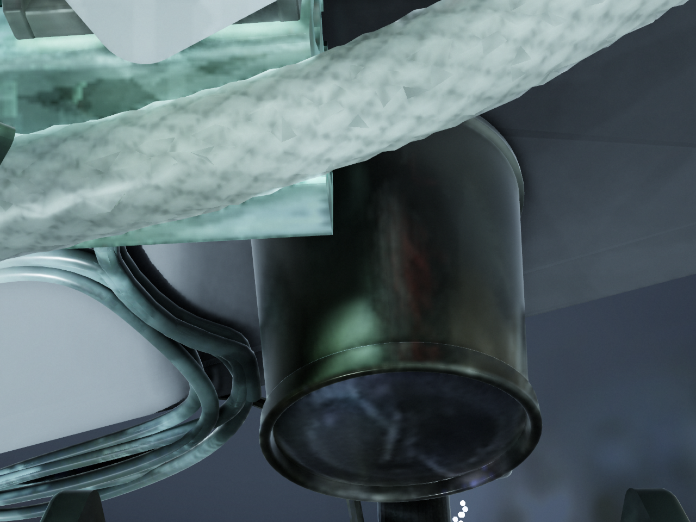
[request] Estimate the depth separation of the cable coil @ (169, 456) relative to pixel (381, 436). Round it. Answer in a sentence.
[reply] The depth offset of the cable coil @ (169, 456) relative to pixel (381, 436) is 12 cm.
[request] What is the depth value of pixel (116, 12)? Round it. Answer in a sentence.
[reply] Relative to the camera, pixel (116, 12) sits at a depth of 8 cm.
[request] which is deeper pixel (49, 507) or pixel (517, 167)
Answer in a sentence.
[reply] As for pixel (49, 507) and pixel (517, 167), the farther away is pixel (517, 167).
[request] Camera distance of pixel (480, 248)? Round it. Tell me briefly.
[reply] In camera coordinates, pixel (480, 248) has a depth of 14 cm.
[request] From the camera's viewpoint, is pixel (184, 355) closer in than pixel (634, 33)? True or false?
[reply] false
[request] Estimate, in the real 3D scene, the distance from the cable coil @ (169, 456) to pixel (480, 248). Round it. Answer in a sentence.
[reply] Taking depth into account, the cable coil @ (169, 456) and pixel (480, 248) are 16 cm apart.
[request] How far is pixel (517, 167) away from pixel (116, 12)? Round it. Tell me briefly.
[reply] The distance separating pixel (517, 167) and pixel (116, 12) is roughly 11 cm.
